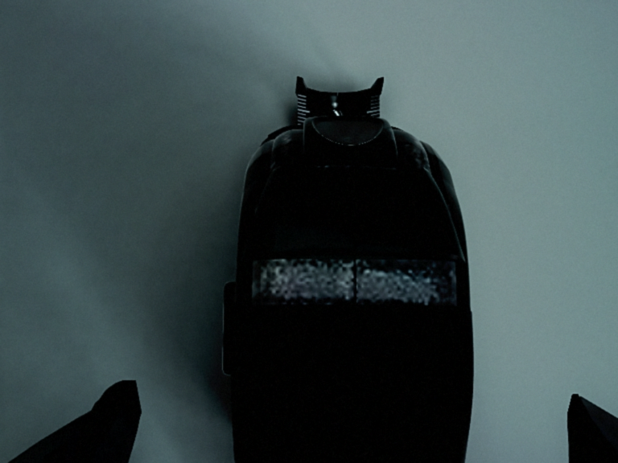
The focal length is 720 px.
What about the tape measure, within 3 centimeters of the jaw tips? Write 1 for yes and 0 for no.
Answer:
0
Forward gap along the approach axis between gripper tips and the surface at column 558, row 72 in cm? Just the number.
Answer:
11.0
For this frame, decide whether the end effector is aligned with the surface at column 559, row 130 to within 3 centimeters. Write 1 for yes and 0 for no.
Answer:
0
Give the straight-line distance between the surface at column 606, row 204 and the tool tip. Report lengths in cm. Just the number.
Answer:
11.5
If the end effector travels 15 centimeters straight along where it's pointed, does it stop short of the surface at column 559, row 130? Write 1 for yes and 0 for no.
Answer:
0
What's the lateral misalignment of the surface at column 558, row 72 relative to the jaws in cm? Just the number. Use signs: + is left.
Answer:
-6.5
